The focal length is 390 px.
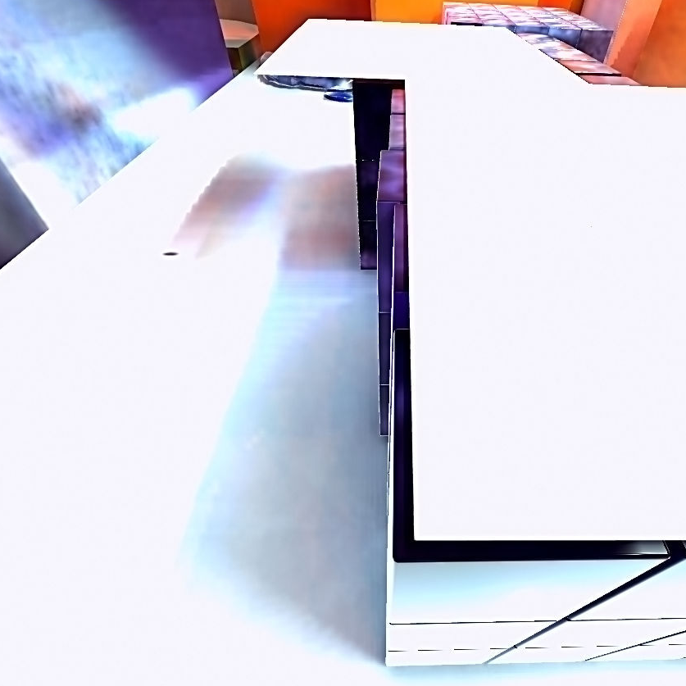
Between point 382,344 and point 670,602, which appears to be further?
point 382,344

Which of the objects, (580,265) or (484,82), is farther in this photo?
(484,82)

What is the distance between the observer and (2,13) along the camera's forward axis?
415 millimetres

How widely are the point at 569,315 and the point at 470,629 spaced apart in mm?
73

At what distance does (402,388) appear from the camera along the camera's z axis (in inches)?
2.60

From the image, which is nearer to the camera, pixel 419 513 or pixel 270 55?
pixel 419 513

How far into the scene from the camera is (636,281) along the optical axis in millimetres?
77

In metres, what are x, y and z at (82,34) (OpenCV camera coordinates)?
(-0.266, -0.334, 0.492)

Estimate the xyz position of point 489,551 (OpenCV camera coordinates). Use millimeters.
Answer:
(20, 27, 46)

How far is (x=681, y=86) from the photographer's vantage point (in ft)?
1.112

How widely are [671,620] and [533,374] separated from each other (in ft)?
0.224

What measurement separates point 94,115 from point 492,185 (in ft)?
1.798

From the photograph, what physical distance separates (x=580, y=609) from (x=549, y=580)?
0.029m

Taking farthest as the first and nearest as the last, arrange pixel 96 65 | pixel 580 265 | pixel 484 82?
pixel 96 65 → pixel 484 82 → pixel 580 265

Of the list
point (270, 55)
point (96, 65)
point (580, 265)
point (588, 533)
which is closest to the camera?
point (588, 533)

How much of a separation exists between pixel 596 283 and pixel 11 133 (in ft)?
1.721

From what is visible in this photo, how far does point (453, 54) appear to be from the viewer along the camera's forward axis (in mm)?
279

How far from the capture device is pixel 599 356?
2.49 inches

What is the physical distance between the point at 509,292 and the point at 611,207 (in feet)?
0.188

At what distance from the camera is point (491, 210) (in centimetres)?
10.5

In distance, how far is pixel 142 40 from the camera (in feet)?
1.900

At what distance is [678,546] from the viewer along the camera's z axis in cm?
4.3

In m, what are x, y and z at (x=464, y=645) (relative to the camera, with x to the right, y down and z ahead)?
(0.036, 0.084, 0.100)
